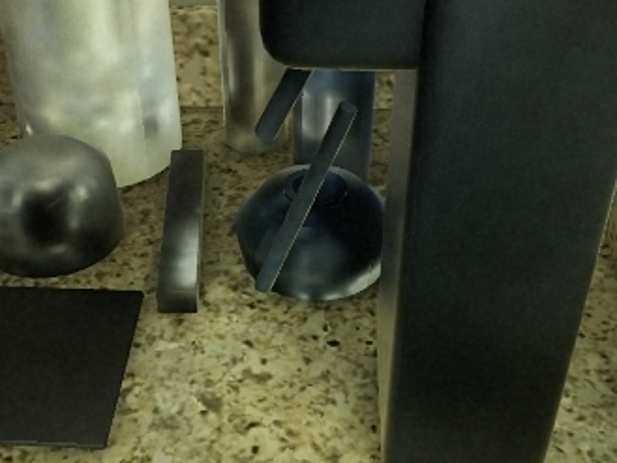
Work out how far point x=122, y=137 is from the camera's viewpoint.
Approx. 785mm
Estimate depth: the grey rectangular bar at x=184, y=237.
Approx. 722mm
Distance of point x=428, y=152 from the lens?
Approx. 417mm
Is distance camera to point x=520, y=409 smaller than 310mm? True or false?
False
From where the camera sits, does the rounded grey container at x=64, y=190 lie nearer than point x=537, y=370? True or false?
False
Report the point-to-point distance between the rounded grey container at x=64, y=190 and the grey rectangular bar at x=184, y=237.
Approx. 100mm
